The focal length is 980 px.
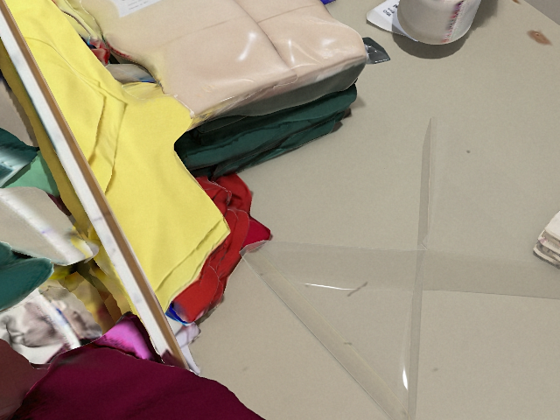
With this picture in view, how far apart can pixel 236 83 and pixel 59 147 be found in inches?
9.66

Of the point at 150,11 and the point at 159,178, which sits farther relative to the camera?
the point at 150,11

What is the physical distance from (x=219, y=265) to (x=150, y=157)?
0.557ft

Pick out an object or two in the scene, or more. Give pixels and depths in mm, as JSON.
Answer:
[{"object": "dark green folded fabric", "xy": [195, 156], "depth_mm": 1225}, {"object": "long wooden stick", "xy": [39, 97], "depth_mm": 1032}, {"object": "cloth", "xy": [136, 80], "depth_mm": 1172}]

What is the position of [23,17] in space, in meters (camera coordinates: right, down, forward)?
(-0.291, -0.217, 1.109)

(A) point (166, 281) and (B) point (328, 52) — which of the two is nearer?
(A) point (166, 281)

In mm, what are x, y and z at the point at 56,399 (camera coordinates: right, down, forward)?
(-218, 184, 954)

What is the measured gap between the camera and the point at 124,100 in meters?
1.155

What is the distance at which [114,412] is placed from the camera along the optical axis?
0.951 meters

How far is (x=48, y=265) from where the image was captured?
102.3 cm

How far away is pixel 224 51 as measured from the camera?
1.205m

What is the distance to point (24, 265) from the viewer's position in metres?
1.022

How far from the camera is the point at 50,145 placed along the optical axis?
104.0cm

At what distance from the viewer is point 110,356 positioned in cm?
98.8

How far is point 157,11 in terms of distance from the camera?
3.997 ft

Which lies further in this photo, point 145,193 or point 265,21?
point 265,21

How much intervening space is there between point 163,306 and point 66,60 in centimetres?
30.1

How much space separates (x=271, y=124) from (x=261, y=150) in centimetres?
3.7
